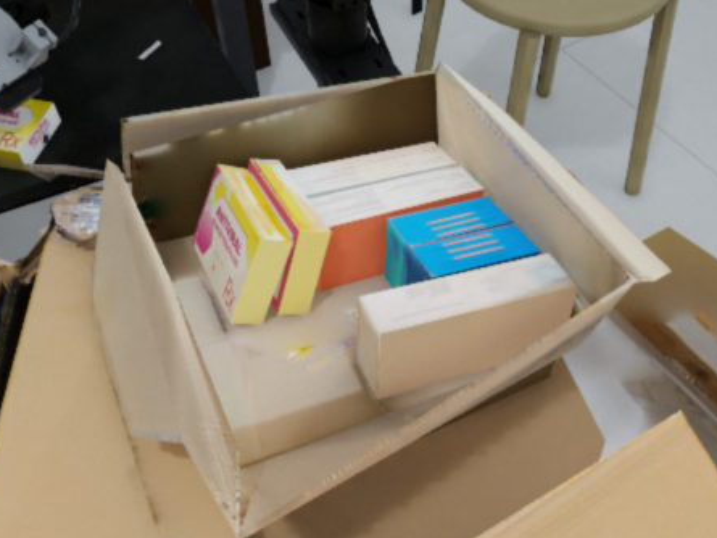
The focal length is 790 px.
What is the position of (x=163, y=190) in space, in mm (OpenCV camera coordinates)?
(-145, -58, 606)

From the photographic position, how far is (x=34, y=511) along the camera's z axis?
1.474 ft

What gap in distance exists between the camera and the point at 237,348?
55.3 centimetres

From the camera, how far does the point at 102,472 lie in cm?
48.2

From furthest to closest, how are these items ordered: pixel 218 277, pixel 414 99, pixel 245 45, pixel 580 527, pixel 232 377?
1. pixel 245 45
2. pixel 414 99
3. pixel 218 277
4. pixel 232 377
5. pixel 580 527

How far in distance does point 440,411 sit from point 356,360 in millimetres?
119

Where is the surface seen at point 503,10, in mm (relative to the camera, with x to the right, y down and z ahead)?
(181, -321, 979)

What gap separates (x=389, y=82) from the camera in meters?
0.631

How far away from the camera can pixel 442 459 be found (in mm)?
569

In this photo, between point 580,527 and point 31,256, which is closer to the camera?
point 580,527

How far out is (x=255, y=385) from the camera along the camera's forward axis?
52.5cm

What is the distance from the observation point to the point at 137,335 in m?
0.480

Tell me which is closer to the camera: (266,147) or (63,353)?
(63,353)

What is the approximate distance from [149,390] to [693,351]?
0.761m

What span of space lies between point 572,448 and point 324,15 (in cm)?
48.6

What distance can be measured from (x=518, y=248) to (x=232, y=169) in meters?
0.221

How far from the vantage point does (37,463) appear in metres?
0.473
